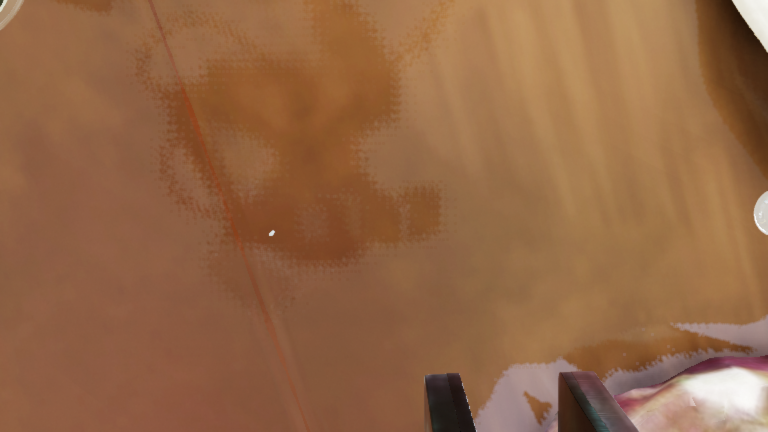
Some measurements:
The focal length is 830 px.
tcp to the spot at (626, 98) along the approach axis, how far
(Unit: millimetres)
about 140 mm

Along the gripper frame's vertical axis, how far is the spot at (626, 98) from where the gripper points (millimetres)?
54 mm up

My fingers vs the spot at (626, 98): how far apart, left to right (millimetres)?
66 mm right

I need the offset from my fingertips to the spot at (266, 185) along my own left/right, up/down and forward/back axes. (Unit: millimetres)
61 mm left, 26 mm up, 126 mm forward

Under 400 mm from my fingertips to the spot at (658, 255)?
yep

